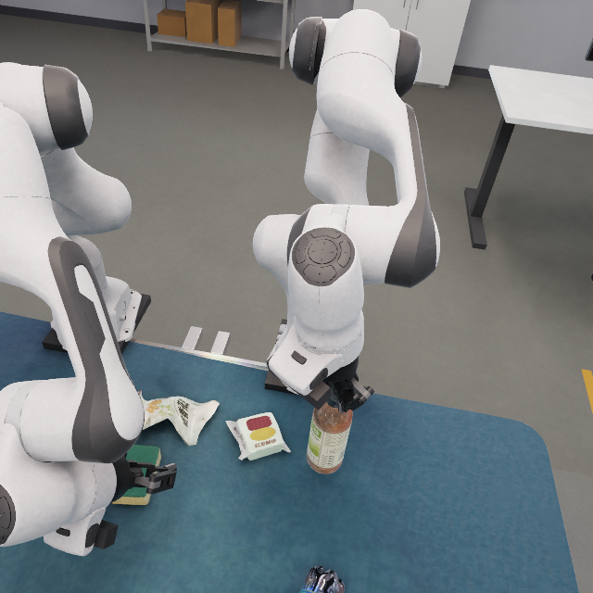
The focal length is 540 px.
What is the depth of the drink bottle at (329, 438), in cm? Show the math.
True span ≈ 6.2 cm
Endpoints: (309, 434), (346, 443)
Apparent span = sqrt((346 - 309)^2 + (443 - 434)^2) = 38 px
Distance = focal length * true span / apparent span = 540 * 6.2 / 38 = 88.1 cm
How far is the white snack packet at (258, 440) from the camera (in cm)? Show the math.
True span ≈ 8.3 cm
Endpoints: (253, 415), (262, 456)
Apparent span = sqrt((262 - 253)^2 + (456 - 415)^2) = 42 px
Distance = focal length * true span / apparent span = 540 * 8.3 / 42 = 106.7 cm
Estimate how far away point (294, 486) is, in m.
0.991
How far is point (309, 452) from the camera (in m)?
0.928
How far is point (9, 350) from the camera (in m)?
1.180
